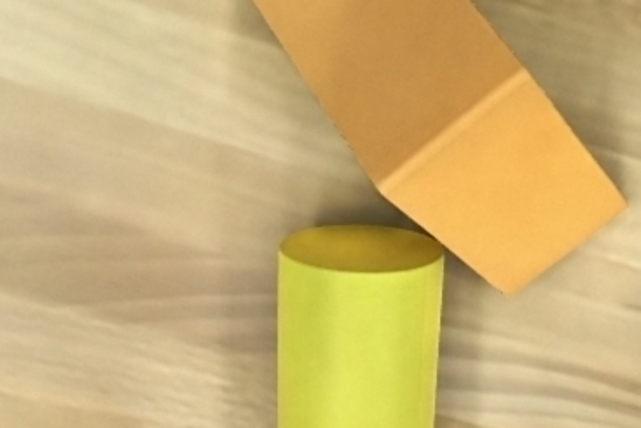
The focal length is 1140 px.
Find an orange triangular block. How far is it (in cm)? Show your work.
Pixel: (414, 96)
Edge pixels: (349, 145), (497, 31)
Apparent span = sqrt((497 - 349)^2 + (145 - 31)^2) = 187 px
True span ≈ 3.7 cm
Distance from the camera = focal length * true span / apparent span = 1140 * 3.7 / 187 = 22.6 cm
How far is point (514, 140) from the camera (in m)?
0.233
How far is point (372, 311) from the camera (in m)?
0.247
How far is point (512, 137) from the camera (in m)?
0.231
